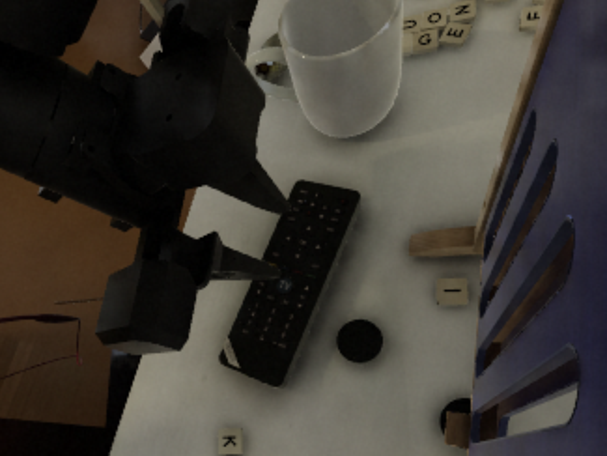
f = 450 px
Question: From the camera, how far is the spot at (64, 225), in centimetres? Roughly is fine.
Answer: The depth of the spot at (64, 225) is 126 centimetres.

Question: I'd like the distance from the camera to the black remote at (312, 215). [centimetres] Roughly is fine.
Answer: From where the picture was taken, the black remote at (312, 215) is about 37 centimetres away.

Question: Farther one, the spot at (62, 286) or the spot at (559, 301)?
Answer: Of the spot at (62, 286) and the spot at (559, 301), the one sitting further away is the spot at (62, 286).

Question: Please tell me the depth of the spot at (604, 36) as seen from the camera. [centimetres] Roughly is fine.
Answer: Looking through the camera, the spot at (604, 36) is about 13 centimetres away.

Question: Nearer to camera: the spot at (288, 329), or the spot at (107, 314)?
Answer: Between the spot at (288, 329) and the spot at (107, 314), the one closer to the camera is the spot at (107, 314).

